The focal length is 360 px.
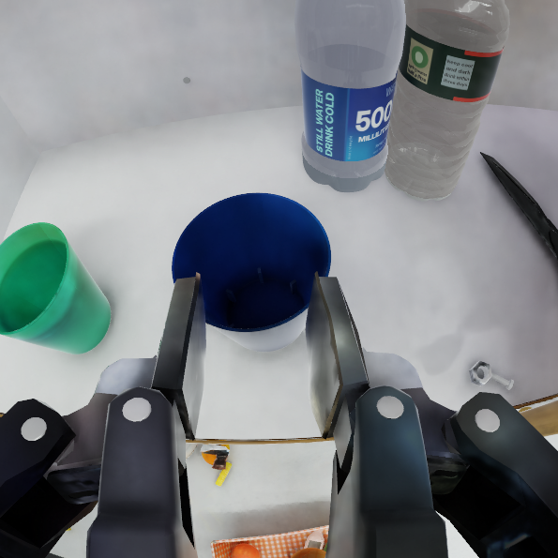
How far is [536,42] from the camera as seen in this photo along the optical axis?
257 millimetres

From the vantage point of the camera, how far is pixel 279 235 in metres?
0.216

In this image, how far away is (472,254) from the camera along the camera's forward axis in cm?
25.4

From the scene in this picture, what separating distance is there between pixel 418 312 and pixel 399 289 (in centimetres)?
2.2

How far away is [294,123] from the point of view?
0.335 m

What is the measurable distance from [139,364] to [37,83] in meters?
0.378

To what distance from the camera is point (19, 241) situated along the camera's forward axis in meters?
0.202

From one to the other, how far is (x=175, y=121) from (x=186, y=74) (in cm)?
6.2

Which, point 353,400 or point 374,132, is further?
point 374,132

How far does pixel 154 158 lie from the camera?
1.079 feet

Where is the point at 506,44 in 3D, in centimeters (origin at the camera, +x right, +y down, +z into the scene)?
(24.4, -23.5, 26.6)

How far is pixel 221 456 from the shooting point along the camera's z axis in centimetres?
62.4

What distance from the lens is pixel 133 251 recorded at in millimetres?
279

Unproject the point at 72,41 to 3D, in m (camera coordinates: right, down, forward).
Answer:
(-0.192, -0.224, 0.248)

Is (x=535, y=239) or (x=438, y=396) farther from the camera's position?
(x=535, y=239)

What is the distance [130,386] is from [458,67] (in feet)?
0.719

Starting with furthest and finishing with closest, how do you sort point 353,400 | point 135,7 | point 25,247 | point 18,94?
point 18,94 > point 135,7 > point 25,247 > point 353,400
